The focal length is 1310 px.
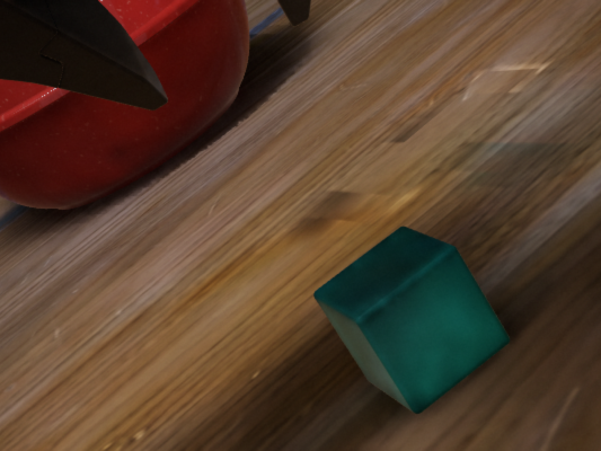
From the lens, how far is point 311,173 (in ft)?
1.393

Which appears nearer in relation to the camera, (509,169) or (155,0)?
(509,169)

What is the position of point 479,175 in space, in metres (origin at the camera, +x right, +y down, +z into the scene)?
(0.048, -0.013, 0.348)

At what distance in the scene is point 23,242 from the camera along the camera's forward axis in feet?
1.805

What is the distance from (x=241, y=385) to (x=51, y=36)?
0.396 ft

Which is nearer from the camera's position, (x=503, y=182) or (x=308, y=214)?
(x=503, y=182)

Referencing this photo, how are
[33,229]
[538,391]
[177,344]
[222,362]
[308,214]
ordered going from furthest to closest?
[33,229]
[308,214]
[177,344]
[222,362]
[538,391]

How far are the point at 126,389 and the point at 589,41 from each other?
6.66 inches

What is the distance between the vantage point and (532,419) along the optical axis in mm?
239

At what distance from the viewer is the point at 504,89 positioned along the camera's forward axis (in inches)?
15.49

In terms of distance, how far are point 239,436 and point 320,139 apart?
6.82 inches

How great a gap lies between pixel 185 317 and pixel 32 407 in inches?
2.07

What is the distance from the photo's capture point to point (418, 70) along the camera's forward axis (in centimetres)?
45.6

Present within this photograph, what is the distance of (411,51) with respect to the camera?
0.480 metres

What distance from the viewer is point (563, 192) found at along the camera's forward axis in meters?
0.313

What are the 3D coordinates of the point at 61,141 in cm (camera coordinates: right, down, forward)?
(-9.2, -3.2, 50.6)

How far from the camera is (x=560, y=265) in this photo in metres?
0.283
